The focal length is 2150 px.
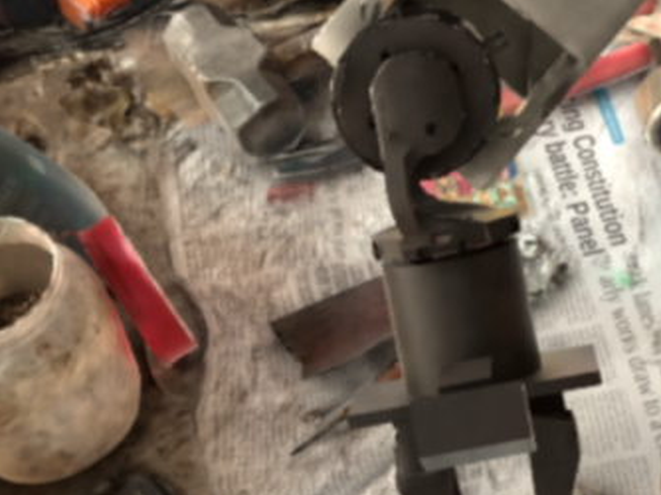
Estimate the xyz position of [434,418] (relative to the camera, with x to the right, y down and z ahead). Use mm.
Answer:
(38, 63, 786)

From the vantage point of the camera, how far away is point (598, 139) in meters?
1.10

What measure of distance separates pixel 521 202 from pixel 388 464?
0.17 meters

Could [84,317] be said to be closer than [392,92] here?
No

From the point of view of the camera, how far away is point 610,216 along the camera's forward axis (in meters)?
1.06

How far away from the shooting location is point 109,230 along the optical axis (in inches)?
39.56

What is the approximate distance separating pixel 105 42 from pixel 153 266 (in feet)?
0.62

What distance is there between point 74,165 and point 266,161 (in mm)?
109

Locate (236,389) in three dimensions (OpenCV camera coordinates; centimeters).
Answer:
(-4.5, 6.8, 103.5)

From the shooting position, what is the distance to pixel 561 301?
1.03 meters

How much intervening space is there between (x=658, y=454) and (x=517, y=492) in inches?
2.56

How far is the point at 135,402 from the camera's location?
102.1 centimetres

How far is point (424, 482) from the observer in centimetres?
85.3

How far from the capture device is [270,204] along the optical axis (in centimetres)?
111.9

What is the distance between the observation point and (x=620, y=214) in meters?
1.06
